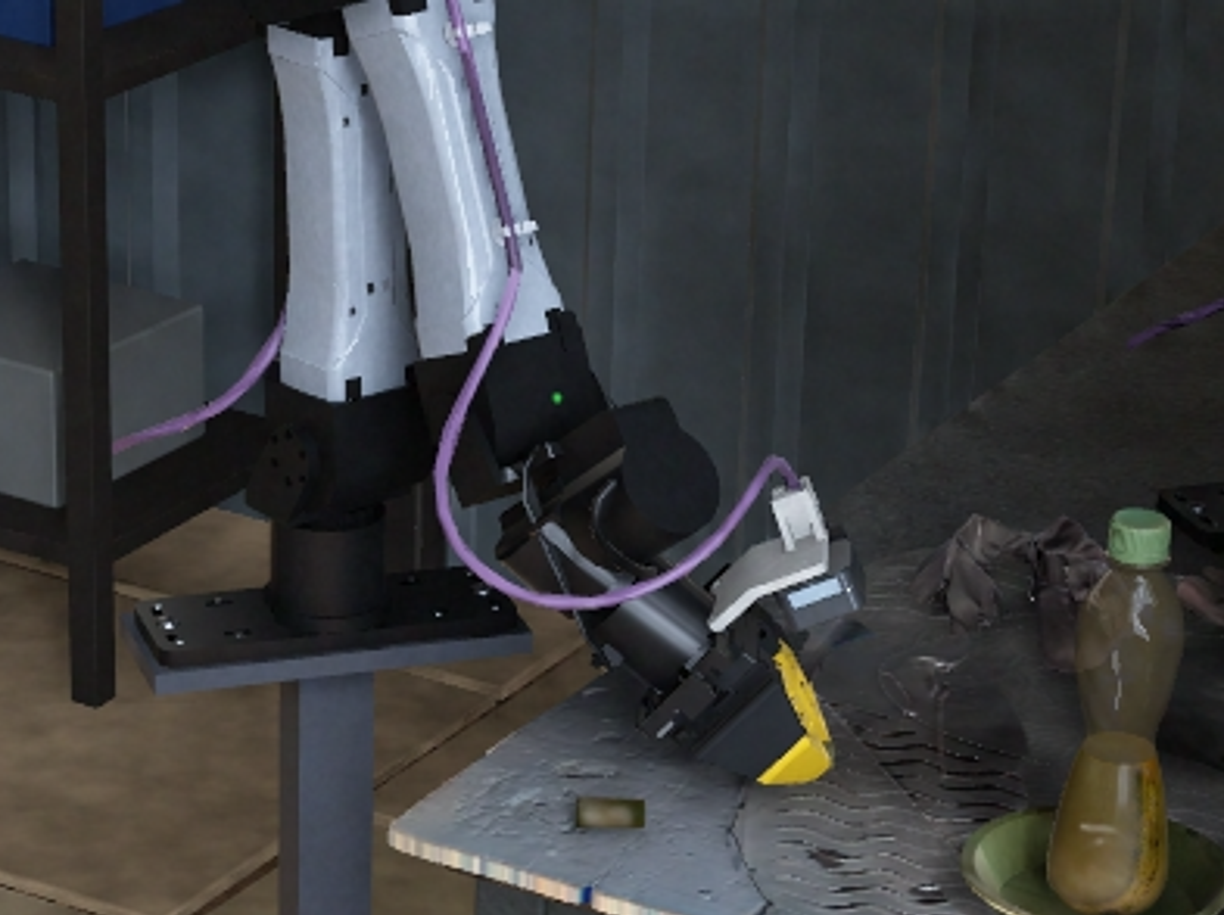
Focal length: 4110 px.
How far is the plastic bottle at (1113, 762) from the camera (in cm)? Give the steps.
Real size ≈ 17.5 cm
Edges: (1103, 914), (1128, 563)
Size in the image = √((1128 − 1103)² + (914 − 563)²) = 352 px
Distance = focal length × real size ÷ size in the image = 4110 × 17.5 ÷ 352 = 204.3 cm
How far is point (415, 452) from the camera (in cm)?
217.8
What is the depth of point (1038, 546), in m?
2.344
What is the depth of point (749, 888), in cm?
200.5
